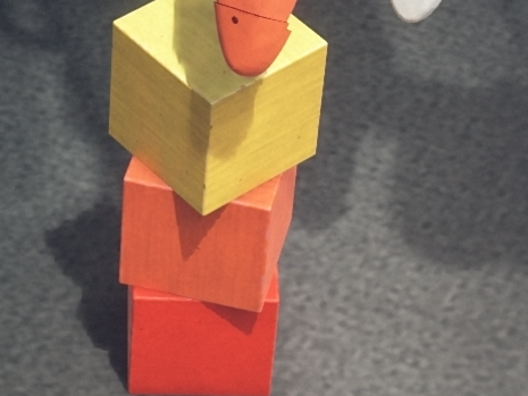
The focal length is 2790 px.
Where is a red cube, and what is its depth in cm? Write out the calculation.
Location: (162, 329)
Edges: (128, 330), (275, 330)
Size in pixels = 275 - 128 = 147 px
Physical size: about 3.0 cm
Depth = focal length * physical size / size in pixels = 2790 * 3.0 / 147 = 56.9 cm
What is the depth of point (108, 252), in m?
0.616
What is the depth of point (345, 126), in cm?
64.8
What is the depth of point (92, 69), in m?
0.659
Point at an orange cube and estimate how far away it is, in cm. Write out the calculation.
Location: (231, 258)
Edges: (121, 229), (283, 239)
Size in pixels = sqrt((283 - 121)^2 + (239 - 229)^2) = 162 px
Physical size: about 3.5 cm
Depth = focal length * physical size / size in pixels = 2790 * 3.5 / 162 = 60.3 cm
